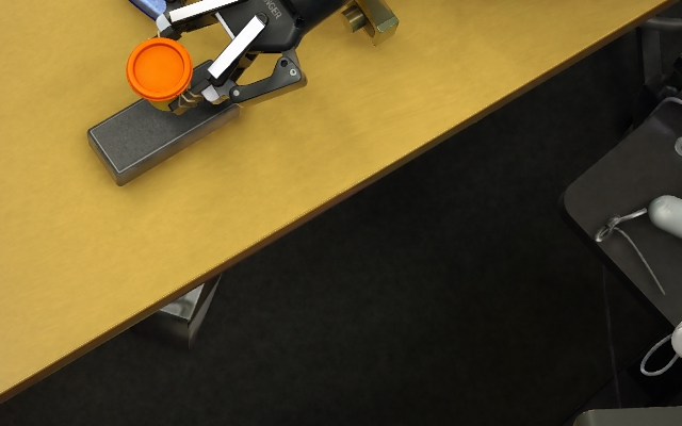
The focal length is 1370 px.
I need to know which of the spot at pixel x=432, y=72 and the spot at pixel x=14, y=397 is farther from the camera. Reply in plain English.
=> That's the spot at pixel x=14, y=397.
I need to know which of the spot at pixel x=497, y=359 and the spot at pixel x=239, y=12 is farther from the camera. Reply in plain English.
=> That's the spot at pixel x=497, y=359.
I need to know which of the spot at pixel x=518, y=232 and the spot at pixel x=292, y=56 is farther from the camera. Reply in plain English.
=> That's the spot at pixel x=518, y=232.
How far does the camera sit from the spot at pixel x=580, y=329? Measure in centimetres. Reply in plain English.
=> 221 cm.
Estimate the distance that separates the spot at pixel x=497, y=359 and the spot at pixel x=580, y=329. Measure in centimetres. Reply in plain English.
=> Straight line: 15 cm.
